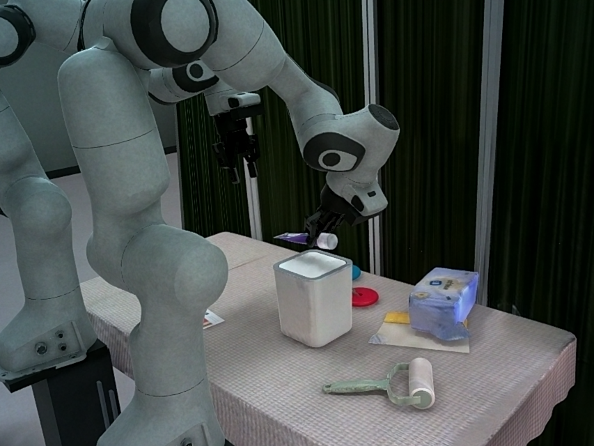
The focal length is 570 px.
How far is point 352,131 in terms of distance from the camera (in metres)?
1.00

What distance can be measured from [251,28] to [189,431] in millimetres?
599

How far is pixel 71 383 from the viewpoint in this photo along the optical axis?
1261mm

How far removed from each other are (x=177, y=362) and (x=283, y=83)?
1.655 feet

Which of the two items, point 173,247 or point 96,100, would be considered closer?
point 96,100

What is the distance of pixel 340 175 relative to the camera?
108.4cm

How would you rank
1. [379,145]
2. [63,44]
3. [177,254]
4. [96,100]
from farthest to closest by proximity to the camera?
1. [63,44]
2. [379,145]
3. [177,254]
4. [96,100]

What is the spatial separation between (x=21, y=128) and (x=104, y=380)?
1.898ft

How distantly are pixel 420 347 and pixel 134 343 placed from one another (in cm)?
62.8

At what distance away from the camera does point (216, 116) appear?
1.37m

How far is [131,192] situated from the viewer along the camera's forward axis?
744 millimetres

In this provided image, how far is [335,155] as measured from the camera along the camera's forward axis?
1.00 metres

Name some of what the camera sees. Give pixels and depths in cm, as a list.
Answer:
- white bin (319, 316): 121.2 cm
- lint roller (425, 396): 100.7 cm
- tissue pack (431, 306): 124.2 cm
- red disc (373, 296): 143.4 cm

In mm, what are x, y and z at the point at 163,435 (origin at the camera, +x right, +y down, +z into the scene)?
(-197, 312, 852)

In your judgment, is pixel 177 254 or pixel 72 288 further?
pixel 72 288

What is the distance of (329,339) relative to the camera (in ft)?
4.10

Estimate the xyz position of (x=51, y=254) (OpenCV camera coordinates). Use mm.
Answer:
(-498, 64, 1181)

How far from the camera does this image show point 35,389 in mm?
1327
